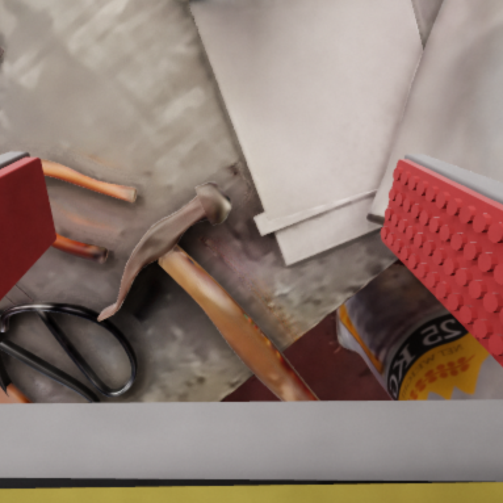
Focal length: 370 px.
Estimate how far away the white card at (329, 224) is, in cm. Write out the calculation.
Real size ≈ 3.0 cm
Opposite edges: (324, 211), (338, 245)
Size in the image = sqrt((338 - 324)^2 + (245 - 211)^2) = 37 px
Depth = focal length * real size / size in the image = 370 * 3.0 / 37 = 30.0 cm
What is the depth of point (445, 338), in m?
0.761
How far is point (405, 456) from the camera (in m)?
0.021
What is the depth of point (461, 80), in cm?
23.6
